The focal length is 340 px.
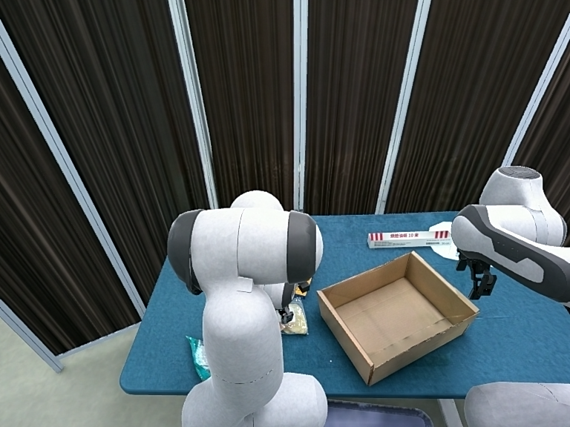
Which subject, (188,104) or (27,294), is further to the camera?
(27,294)

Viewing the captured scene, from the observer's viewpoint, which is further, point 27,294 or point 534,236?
point 27,294

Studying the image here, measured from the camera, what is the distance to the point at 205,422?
0.541 m

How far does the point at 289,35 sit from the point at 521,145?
39.62 inches

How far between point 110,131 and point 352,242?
102.0cm

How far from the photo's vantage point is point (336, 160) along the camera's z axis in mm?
1536

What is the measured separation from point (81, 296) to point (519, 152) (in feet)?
6.615

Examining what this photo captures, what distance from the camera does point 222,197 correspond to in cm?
156.9

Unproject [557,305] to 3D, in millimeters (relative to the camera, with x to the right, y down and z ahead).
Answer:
(925, 314, 1144)

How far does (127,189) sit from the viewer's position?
137.8cm

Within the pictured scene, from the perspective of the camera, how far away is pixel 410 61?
132.6 centimetres

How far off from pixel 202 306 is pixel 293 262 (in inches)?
33.27

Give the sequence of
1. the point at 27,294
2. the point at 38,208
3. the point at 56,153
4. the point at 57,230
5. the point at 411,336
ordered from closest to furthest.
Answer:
1. the point at 411,336
2. the point at 56,153
3. the point at 38,208
4. the point at 57,230
5. the point at 27,294

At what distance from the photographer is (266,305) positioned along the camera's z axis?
0.432m

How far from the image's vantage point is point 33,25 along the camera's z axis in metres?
0.970

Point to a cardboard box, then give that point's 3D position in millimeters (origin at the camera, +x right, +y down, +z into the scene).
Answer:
(378, 327), at (306, 371, 1095)

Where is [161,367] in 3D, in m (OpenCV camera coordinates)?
(-0.373, 0.465, 1.016)

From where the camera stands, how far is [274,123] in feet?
4.442
